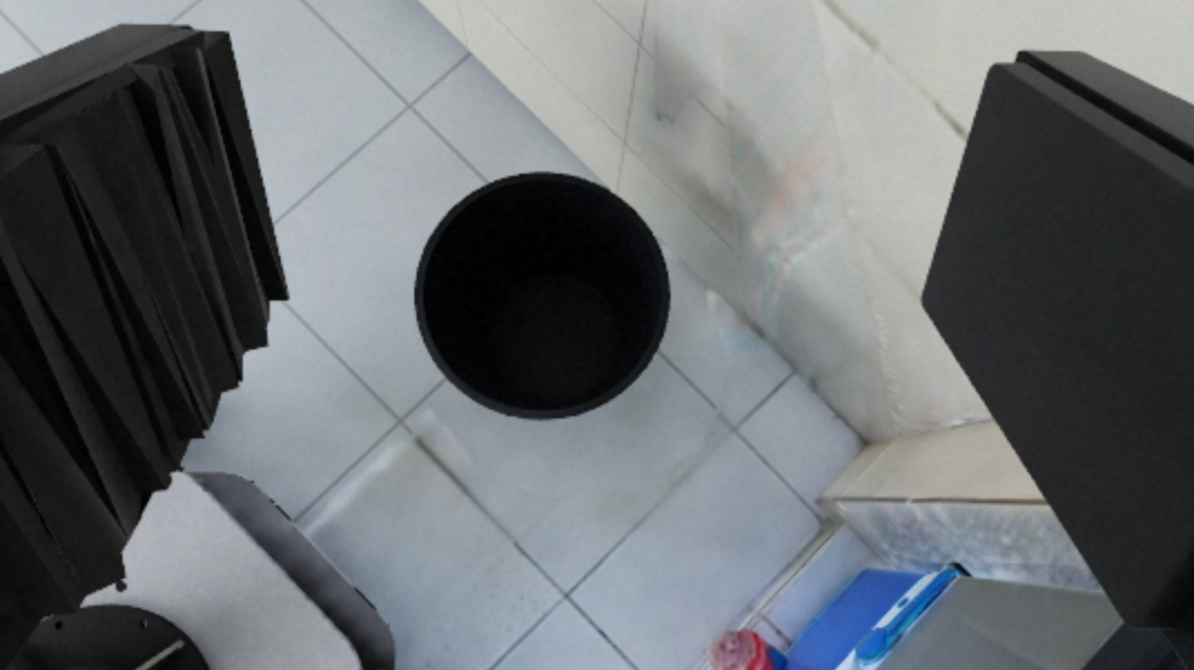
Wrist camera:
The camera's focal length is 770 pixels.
- true width of the black bucket at <580, 317> (meters): 0.31
